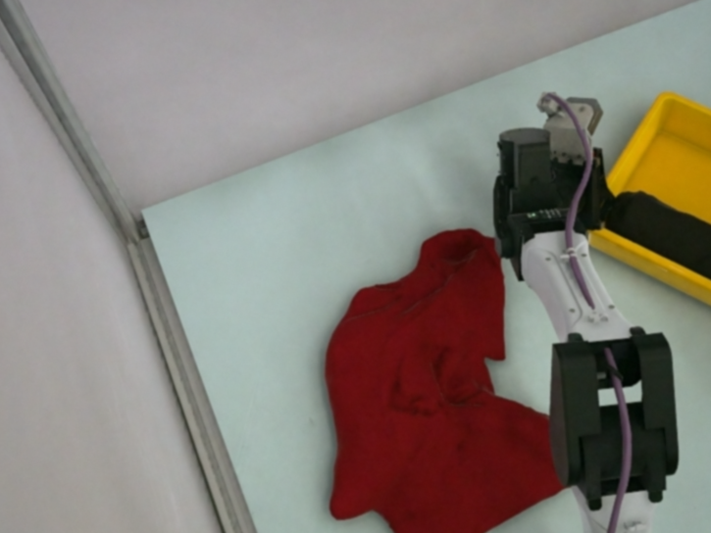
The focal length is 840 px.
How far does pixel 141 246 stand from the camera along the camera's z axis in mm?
1166

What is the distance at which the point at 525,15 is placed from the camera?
114.4 centimetres

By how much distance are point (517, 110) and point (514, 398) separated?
1.414ft

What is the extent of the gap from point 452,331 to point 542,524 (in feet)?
0.799

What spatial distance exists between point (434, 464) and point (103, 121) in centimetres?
55.3

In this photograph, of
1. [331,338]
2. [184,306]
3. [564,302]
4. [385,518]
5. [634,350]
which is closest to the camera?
[634,350]

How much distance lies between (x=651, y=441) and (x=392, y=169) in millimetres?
596

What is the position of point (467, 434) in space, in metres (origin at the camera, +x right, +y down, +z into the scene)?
(0.127, 0.191, 0.955)

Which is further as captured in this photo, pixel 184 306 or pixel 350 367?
pixel 184 306

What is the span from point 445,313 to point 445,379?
0.266 feet

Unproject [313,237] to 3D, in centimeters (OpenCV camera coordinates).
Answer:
(-5.7, -3.9, 113.5)

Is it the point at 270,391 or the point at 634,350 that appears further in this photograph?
the point at 270,391

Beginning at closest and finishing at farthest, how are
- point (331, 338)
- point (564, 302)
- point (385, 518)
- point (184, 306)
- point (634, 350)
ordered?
point (634, 350) < point (564, 302) < point (385, 518) < point (331, 338) < point (184, 306)

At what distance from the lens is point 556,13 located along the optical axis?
1.169 m

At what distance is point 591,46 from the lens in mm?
1258

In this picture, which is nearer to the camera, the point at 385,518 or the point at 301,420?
the point at 385,518

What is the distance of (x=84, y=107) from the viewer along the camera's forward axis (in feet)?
3.119

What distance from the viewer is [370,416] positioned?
0.959 meters

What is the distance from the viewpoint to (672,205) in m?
1.129

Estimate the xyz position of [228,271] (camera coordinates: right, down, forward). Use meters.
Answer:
(-0.168, 0.007, 1.117)

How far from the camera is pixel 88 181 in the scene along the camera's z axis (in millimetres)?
1001

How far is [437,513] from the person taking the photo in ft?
3.071

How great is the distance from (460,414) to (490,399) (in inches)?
1.72
